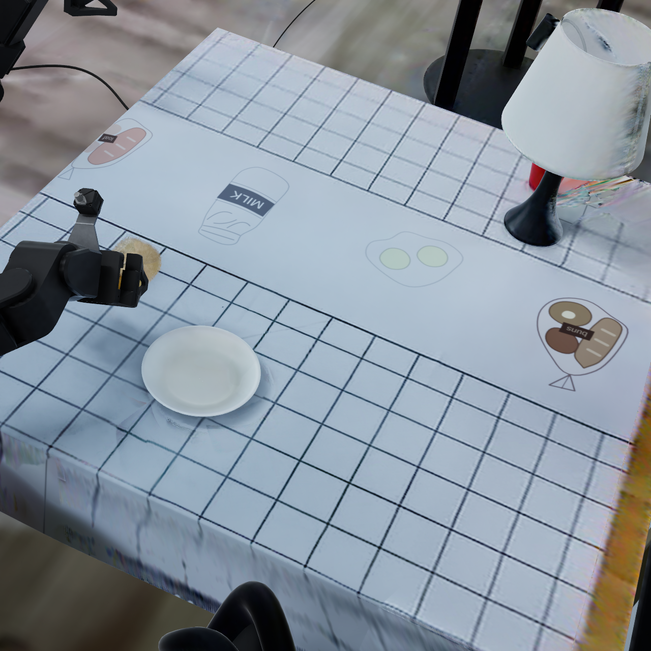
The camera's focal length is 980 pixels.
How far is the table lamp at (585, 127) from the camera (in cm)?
140.3
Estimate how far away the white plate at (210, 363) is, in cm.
129.3
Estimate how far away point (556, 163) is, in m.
1.421
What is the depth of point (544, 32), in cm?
142.3
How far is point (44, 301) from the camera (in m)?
1.087
